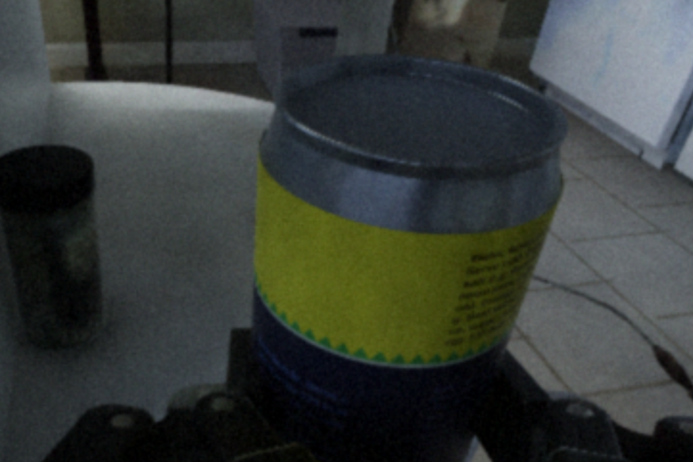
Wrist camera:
Compared with the fingertips, the small jar sits off to the side by 11.7 centimeters to the left.
The axial distance from the jaws to the small jar is 11.3 centimeters.
